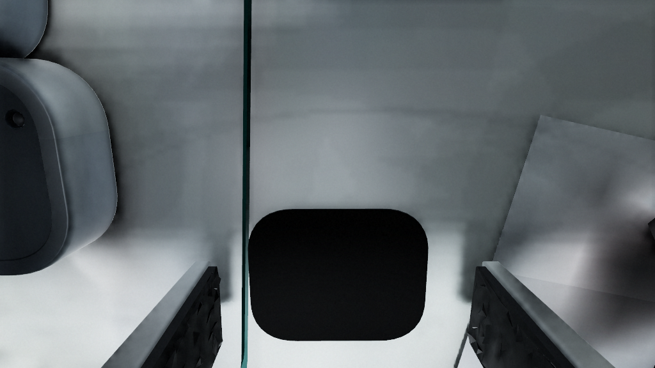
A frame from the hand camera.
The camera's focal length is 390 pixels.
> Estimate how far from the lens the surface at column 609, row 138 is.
4.2 inches
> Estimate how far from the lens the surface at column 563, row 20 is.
3.9 inches
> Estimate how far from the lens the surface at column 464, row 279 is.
4.6 inches
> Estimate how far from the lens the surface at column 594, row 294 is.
4.6 inches
